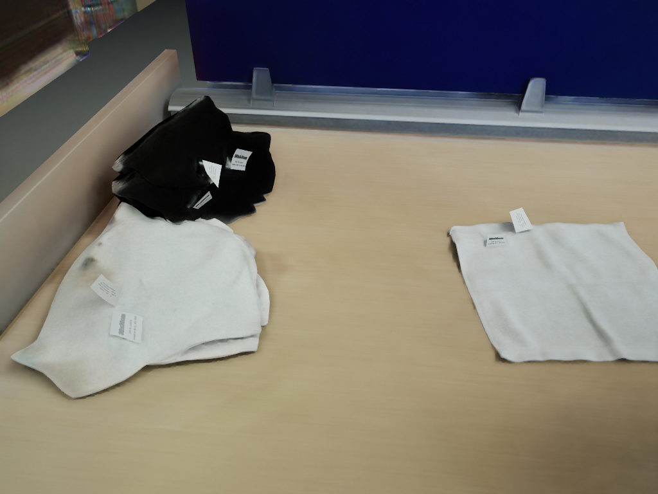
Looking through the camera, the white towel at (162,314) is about 724 mm away.
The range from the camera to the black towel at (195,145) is 944 mm.
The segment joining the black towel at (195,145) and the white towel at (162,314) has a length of 341 mm.
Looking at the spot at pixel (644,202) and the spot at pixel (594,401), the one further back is the spot at pixel (644,202).
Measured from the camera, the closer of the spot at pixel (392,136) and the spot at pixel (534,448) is the spot at pixel (534,448).
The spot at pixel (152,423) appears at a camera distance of 638 mm.
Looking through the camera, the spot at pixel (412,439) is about 621 mm away.
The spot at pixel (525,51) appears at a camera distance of 1149 mm.
